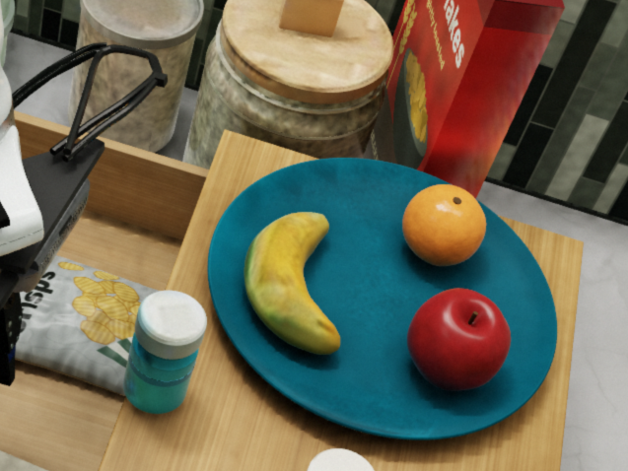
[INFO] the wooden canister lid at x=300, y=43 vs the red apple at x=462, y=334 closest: The red apple.
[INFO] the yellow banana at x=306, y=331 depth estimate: 983 mm.
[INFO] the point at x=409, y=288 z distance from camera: 1069 mm.
